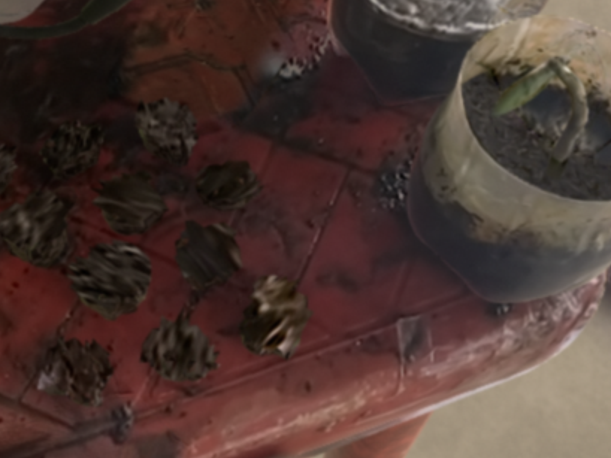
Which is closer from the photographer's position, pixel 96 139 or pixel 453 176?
pixel 453 176

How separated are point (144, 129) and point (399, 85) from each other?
5.36 inches

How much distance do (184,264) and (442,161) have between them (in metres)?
0.127

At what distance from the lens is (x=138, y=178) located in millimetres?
411

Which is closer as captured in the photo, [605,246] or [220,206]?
[605,246]

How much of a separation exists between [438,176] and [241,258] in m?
0.100

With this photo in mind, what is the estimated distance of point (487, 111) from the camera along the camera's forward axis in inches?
15.41

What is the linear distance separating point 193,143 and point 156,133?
21 mm

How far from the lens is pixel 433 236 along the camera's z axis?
0.391 meters

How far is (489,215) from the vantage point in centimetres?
35.7

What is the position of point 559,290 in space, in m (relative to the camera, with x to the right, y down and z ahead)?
(0.115, 0.028, 0.389)

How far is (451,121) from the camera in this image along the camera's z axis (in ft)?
1.188

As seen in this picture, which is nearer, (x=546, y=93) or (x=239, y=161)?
(x=546, y=93)

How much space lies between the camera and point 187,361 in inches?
14.52

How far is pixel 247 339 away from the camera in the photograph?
0.377 meters

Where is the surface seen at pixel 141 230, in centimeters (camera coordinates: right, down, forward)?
(-8.1, 0.1, 40.7)

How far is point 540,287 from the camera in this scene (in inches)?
15.04

